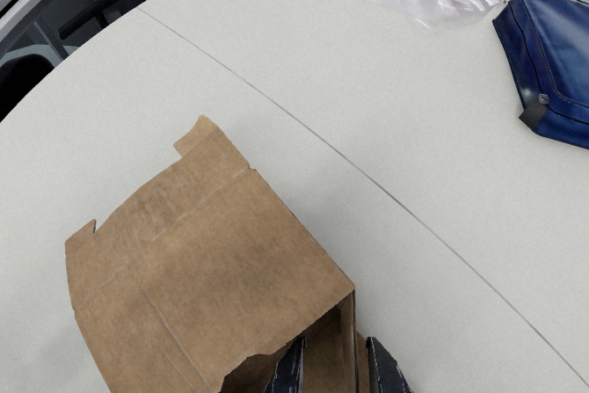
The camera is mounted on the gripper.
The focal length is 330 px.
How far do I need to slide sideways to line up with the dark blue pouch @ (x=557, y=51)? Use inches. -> Right: 7.2 in
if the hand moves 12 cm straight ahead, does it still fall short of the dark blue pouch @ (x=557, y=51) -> Yes
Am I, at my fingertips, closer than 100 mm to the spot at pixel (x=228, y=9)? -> No
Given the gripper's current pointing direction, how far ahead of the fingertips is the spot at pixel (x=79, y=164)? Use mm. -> 134 mm
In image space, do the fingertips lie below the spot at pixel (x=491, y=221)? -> Yes
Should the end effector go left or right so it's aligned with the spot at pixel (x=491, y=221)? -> Right
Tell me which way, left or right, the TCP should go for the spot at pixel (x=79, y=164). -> Left
